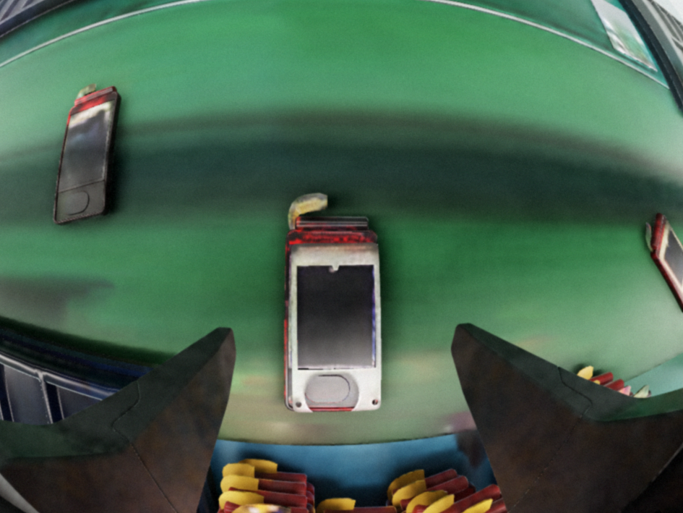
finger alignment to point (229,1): 90 mm to the left / 196 mm up.
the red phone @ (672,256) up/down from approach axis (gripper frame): 17 mm down.
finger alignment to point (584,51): 306 mm to the right / 192 mm up.
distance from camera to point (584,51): 239 mm.
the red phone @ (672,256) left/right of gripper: Right.
